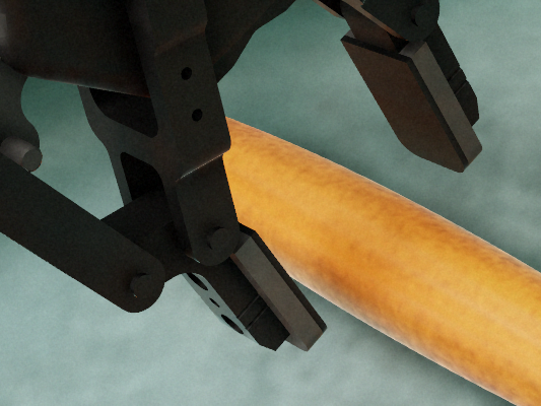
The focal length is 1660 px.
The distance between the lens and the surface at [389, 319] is 14.4 inches.
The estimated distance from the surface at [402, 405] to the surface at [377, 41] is 3.2 inches.
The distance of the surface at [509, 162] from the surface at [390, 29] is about 2.9 inches.
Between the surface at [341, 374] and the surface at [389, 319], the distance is 1.0 inches.
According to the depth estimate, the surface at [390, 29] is 13.7 inches from the camera.
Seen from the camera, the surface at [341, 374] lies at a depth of 15.2 inches.
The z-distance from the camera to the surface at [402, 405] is 14.7 inches.
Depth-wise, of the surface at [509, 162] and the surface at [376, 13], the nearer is the surface at [376, 13].
